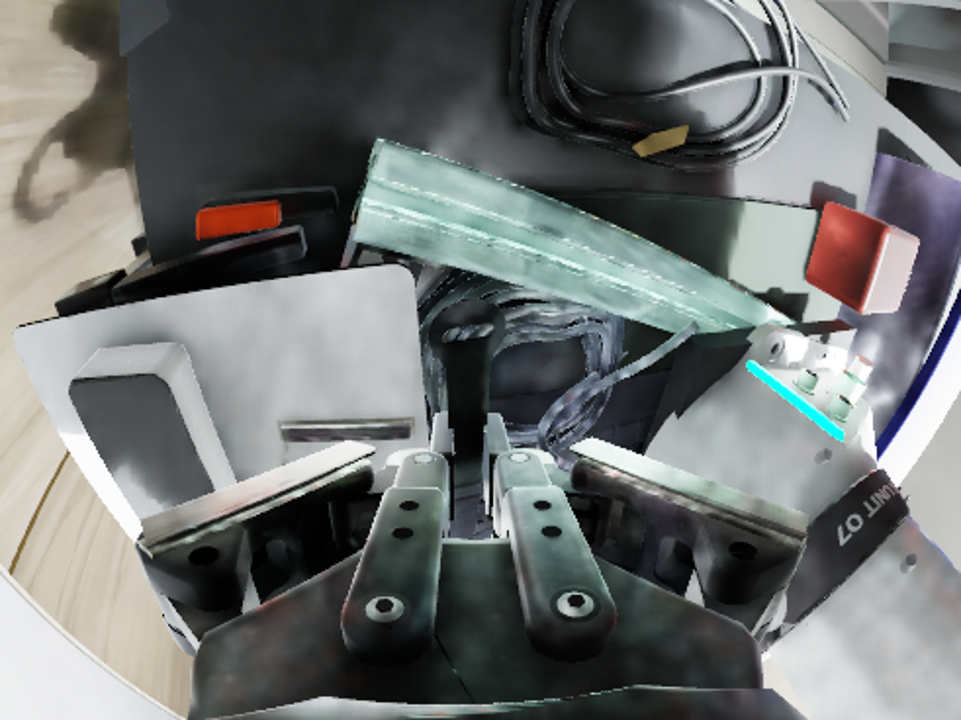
distance left right from fingers to the cable coil seen at <525, 44>?
2.7 centimetres to the right
How should the jaws travel relative to themselves to get to the red box seen at <877, 261>?
30.4 centimetres to the right, then 8.1 centimetres up, then 7.7 centimetres forward
Up or down in my own frame, to aim at the cable coil seen at <525, 44>?
Up
How far away along the pointing direction is the cable coil seen at <525, 44> from the gripper fingertips?
Roughly 4.5 centimetres
